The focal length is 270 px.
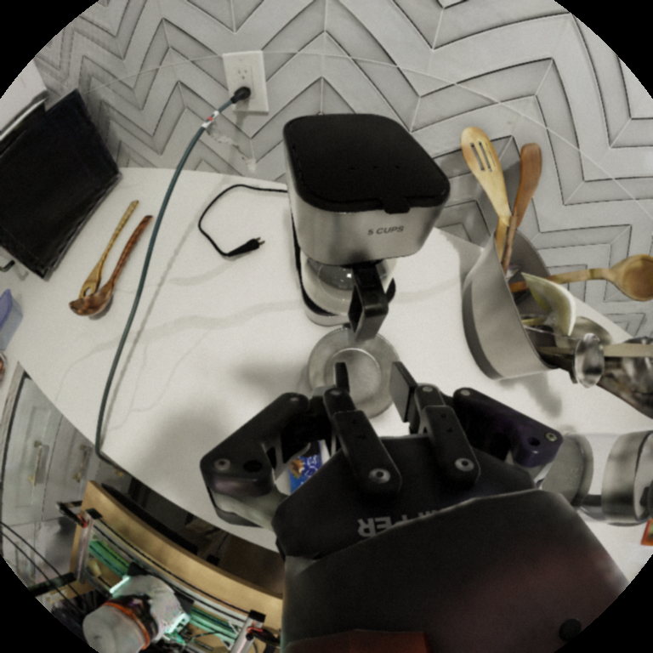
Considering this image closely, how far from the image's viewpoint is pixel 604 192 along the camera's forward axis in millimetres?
244

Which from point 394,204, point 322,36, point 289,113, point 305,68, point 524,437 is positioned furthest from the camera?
point 289,113

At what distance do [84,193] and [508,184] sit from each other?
946 mm

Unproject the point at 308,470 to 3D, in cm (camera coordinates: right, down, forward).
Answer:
(-2.4, 19.3, 33.2)

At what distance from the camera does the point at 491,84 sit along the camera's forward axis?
0.216 meters

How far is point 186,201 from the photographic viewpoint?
52.0 cm

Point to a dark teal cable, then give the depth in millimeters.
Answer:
(208, 127), 323 millimeters

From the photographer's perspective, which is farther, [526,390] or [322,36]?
[526,390]

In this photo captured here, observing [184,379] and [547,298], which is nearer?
[547,298]

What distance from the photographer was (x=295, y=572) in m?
0.040

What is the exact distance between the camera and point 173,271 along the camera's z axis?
45.0 cm

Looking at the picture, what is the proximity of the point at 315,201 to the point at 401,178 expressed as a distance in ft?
0.256

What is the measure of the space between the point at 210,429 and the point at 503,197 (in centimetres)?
53.8

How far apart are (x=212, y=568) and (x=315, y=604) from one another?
683 millimetres

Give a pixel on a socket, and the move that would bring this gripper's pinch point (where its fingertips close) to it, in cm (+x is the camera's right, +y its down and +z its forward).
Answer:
[241, 65], offset (-16.5, -45.7, 12.0)

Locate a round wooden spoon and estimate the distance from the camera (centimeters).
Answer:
[628, 277], 20.0 centimeters

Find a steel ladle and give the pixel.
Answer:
[593, 349]

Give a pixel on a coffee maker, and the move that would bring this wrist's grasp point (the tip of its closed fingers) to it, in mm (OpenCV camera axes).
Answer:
(315, 160), offset (-35, -171, 34)

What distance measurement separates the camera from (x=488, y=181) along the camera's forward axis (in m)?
0.296

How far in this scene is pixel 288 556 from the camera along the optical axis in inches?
1.95

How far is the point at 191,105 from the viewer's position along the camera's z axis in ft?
1.246

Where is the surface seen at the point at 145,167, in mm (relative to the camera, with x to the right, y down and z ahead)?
(-524, -460, 580)
